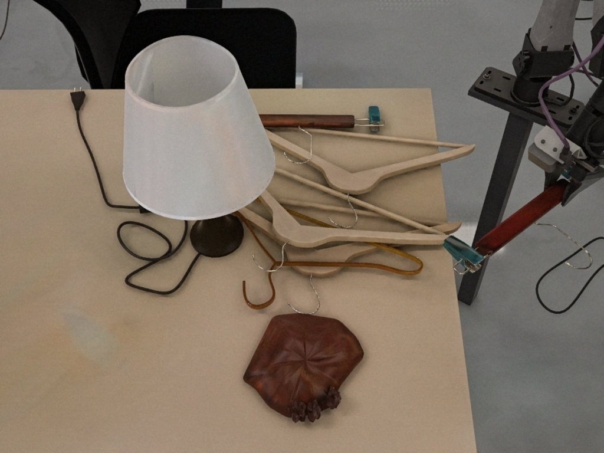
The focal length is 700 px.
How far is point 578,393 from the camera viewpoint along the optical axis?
177.8 centimetres

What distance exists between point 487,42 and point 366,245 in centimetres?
170.8

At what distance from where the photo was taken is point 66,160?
129.8 centimetres

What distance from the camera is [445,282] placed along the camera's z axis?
44.18 inches

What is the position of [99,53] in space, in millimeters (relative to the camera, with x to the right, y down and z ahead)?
(-488, -418, 1701)

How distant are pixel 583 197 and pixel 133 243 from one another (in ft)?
4.927

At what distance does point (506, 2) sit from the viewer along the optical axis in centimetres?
273.1

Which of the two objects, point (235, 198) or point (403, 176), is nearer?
point (235, 198)

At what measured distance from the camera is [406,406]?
1.001 m

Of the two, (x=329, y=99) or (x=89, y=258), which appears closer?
(x=89, y=258)

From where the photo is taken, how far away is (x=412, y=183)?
124.6 cm

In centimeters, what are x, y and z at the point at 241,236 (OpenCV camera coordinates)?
(-10.1, 1.7, 117.6)

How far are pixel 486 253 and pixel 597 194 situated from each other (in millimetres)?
1321

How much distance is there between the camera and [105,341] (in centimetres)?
107.4

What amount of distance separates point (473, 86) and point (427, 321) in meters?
0.533

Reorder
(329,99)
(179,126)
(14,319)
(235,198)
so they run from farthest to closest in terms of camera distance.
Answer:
(329,99) > (14,319) > (235,198) > (179,126)

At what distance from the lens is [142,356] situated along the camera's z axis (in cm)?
105.8

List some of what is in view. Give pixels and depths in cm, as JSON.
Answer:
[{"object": "black lamp cord", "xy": [164, 256], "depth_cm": 115.5}, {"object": "reddish-brown trouser hanger", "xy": [459, 248], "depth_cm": 100.3}, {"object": "pale wooden hanger", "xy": [344, 179], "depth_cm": 122.4}, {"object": "brown leather pouch", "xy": [298, 367], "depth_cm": 100.5}, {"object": "table lamp", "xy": [181, 100], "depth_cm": 106.4}, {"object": "brown trouser hanger", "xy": [343, 121], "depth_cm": 130.8}]
